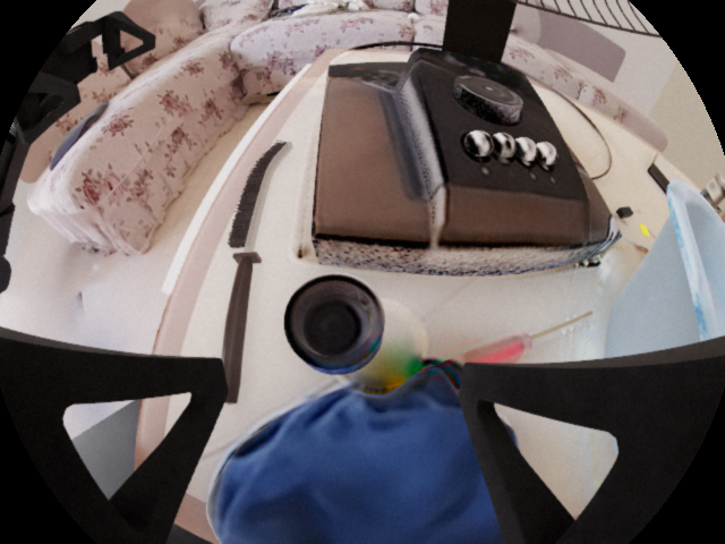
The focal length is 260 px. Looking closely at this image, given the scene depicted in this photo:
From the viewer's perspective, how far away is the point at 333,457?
9.0 centimetres

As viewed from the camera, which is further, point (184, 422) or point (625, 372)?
point (184, 422)

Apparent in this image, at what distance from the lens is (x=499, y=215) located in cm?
13.3

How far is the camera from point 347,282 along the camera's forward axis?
14.1 centimetres

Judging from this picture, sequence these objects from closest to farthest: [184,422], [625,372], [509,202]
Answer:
1. [625,372]
2. [184,422]
3. [509,202]

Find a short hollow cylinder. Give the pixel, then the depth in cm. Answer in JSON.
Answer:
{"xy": [334, 326], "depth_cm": 14.4}

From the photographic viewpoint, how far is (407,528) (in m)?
0.072

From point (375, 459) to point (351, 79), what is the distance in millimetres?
331

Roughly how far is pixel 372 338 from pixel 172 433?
0.098 meters

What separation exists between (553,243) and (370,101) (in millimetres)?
195

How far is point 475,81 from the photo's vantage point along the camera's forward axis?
0.151m

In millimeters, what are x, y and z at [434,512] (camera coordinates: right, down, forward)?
(29, 98, 72)

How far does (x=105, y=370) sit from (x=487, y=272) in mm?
188

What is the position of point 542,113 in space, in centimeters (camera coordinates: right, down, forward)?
(14.9, -13.1, 15.4)

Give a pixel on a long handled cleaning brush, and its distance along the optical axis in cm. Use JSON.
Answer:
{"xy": [259, 177], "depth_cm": 20.0}

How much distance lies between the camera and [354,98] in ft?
0.708

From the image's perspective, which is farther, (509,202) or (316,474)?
(509,202)

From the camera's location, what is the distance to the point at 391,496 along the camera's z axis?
7.9cm

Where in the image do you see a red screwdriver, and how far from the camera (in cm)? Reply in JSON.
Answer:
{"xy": [500, 347], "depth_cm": 12.8}

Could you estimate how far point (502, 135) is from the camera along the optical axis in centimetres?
13.1
